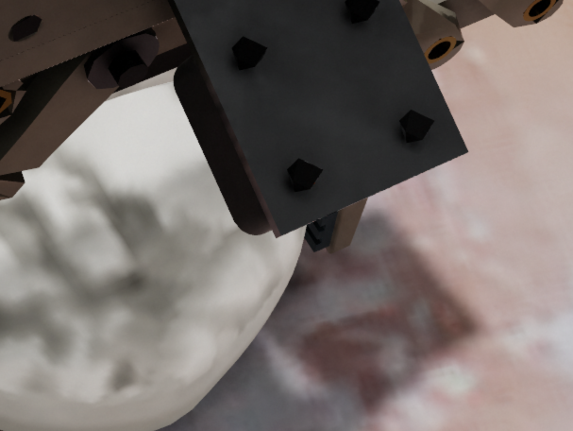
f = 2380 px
When you look at this picture and think about how far things are from the camera, which would you say is nearer, the spot at pixel <85, 72> or the spot at pixel <364, 352>? Format: JSON
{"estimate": "spot at pixel <85, 72>"}
Which would the camera see as farther away: the spot at pixel <353, 69> or the spot at pixel <394, 402>? Format: JSON
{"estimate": "spot at pixel <394, 402>"}
What is the Euclidean distance between the spot at pixel <276, 77> and the spot at pixel <364, 352>, in centimetres? Format: JSON
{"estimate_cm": 12.7}
how far away is the spot at pixel <531, 250> from the camera in this shot
(in centimetres) Format: JSON
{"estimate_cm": 42.1}
From the camera, how far is the spot at pixel <276, 77>, in centimetres? Format: JSON
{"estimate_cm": 28.6}
